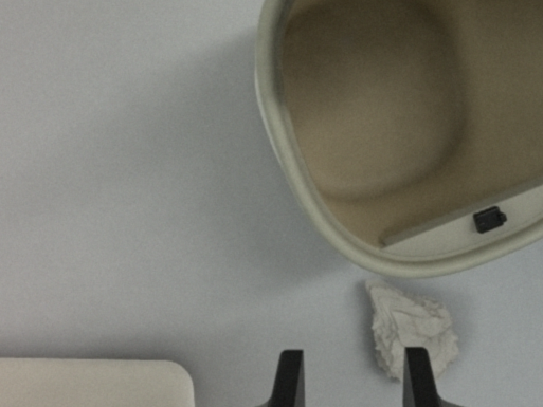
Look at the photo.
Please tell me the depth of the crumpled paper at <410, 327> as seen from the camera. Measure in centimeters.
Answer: 34.3 cm
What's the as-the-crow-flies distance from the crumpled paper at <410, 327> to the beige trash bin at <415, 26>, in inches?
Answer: 6.7 in
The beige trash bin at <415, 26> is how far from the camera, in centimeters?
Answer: 34.9 cm
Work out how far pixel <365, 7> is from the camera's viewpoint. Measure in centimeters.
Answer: 34.5 cm
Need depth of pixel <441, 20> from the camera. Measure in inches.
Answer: 13.5 in
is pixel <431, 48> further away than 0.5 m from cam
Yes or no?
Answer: no
